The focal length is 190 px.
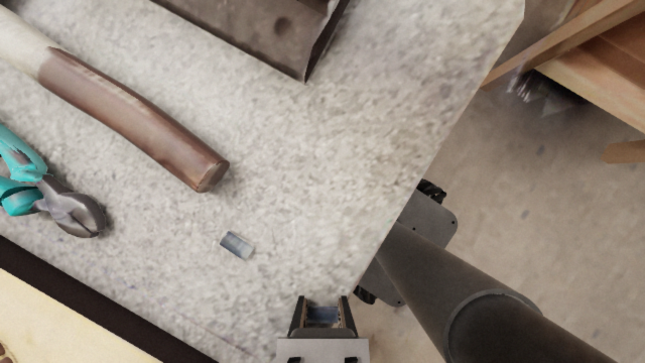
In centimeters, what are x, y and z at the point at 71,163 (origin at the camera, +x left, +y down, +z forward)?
(19.1, -1.3, 14.8)

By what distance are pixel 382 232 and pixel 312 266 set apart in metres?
0.06

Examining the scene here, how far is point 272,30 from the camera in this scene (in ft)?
0.44

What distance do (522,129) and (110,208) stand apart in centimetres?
167.5

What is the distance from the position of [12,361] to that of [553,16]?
2112mm

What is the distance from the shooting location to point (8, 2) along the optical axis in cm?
14.5

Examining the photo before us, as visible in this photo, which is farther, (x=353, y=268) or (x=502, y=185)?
(x=502, y=185)

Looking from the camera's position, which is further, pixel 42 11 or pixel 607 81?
pixel 607 81

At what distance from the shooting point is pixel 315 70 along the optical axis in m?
0.15

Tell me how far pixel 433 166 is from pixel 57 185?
1299 millimetres

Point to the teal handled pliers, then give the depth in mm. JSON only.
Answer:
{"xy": [26, 166], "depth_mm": 133}

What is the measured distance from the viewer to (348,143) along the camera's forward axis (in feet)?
0.48

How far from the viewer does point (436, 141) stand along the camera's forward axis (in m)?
0.15

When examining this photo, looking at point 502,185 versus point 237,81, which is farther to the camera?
point 502,185

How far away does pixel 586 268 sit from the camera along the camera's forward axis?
3.751 feet

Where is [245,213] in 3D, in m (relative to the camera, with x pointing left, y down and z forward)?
(0.059, 0.024, 0.149)

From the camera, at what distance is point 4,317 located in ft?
0.43

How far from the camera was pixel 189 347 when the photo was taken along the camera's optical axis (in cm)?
14.9
